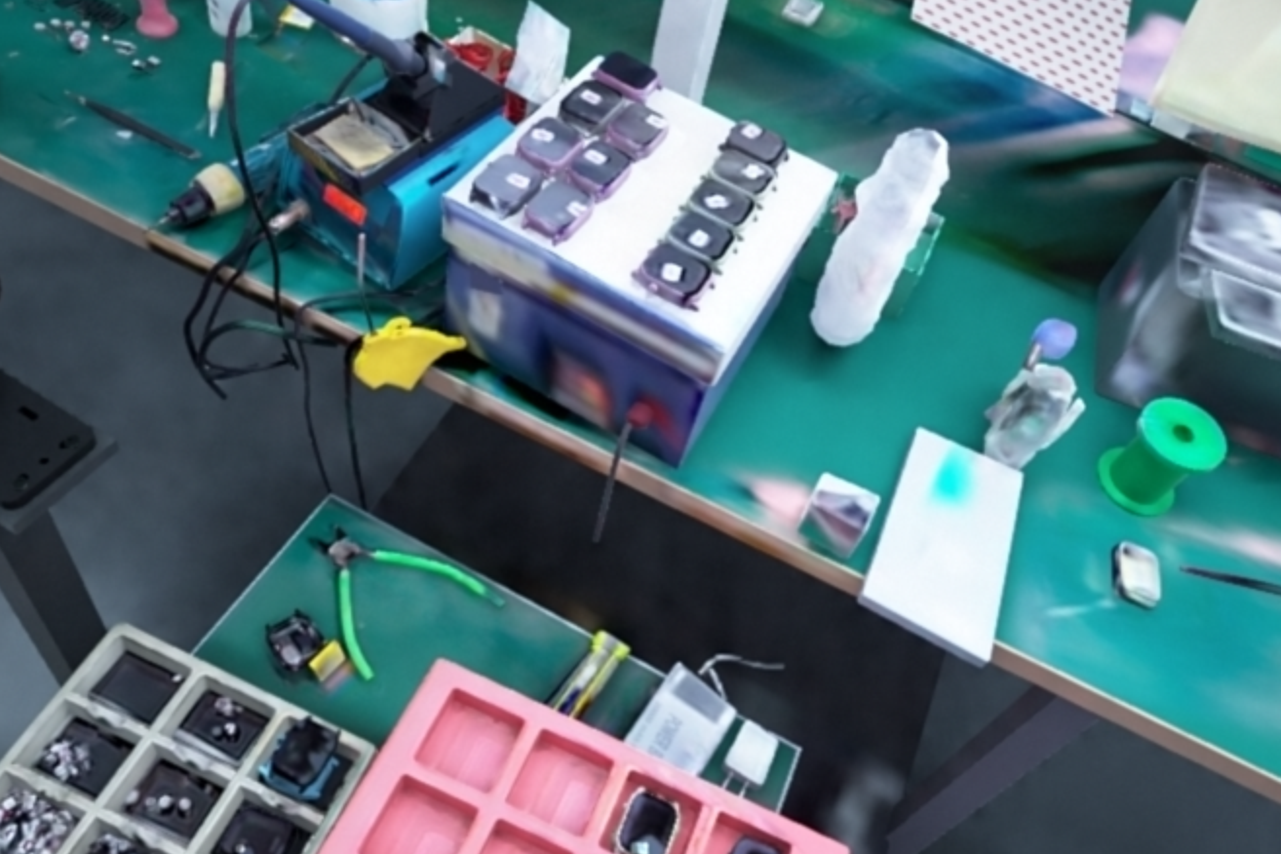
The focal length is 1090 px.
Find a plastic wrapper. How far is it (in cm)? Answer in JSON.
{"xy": [544, 69], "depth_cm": 92.6}
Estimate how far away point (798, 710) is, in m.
1.286
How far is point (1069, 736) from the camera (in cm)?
93.1
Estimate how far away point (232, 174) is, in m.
0.856
